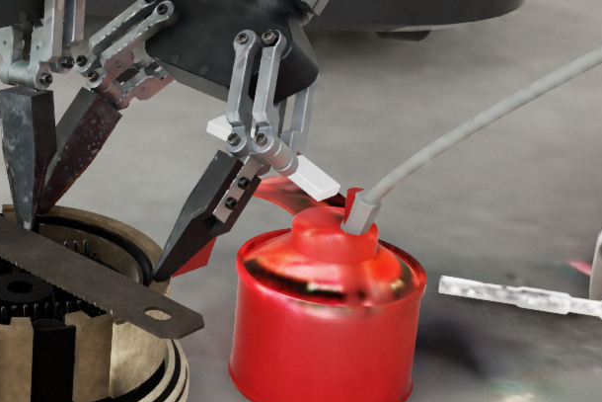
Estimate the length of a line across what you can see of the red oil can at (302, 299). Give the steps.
Physical span ≈ 8.1 cm
Edges: (237, 291), (418, 315)
Apparent span = √((418 − 237)² + (315 − 291)²) = 183 px
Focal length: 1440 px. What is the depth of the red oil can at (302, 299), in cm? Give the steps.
Depth = focal length × physical span / apparent span = 1440 × 8.1 / 183 = 63.7 cm
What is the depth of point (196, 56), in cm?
62.8
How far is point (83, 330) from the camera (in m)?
0.558
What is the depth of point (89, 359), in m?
0.564
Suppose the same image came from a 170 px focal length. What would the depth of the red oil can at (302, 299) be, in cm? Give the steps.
Depth = focal length × physical span / apparent span = 170 × 8.1 / 183 = 7.5 cm
